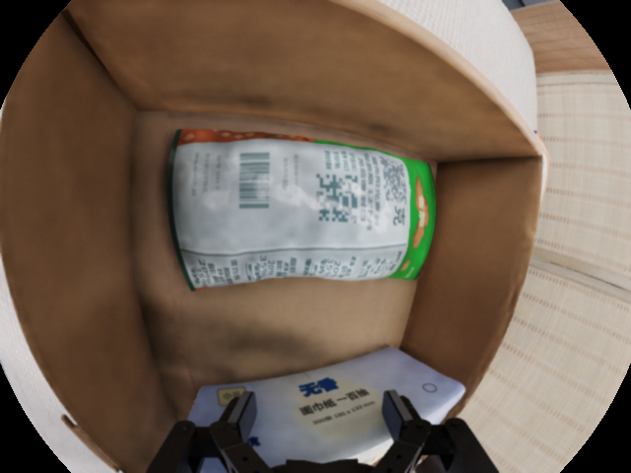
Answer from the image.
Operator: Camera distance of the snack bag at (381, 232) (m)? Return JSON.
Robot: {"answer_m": 0.136}
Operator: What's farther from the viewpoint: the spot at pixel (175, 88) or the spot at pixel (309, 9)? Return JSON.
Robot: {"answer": "spot at pixel (175, 88)"}
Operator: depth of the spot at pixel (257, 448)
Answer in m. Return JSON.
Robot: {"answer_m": 0.097}
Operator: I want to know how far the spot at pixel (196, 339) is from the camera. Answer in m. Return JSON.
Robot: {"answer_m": 0.145}
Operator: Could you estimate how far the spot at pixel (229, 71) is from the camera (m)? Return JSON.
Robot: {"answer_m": 0.075}
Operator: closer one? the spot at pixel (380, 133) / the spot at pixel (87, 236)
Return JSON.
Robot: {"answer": "spot at pixel (87, 236)"}
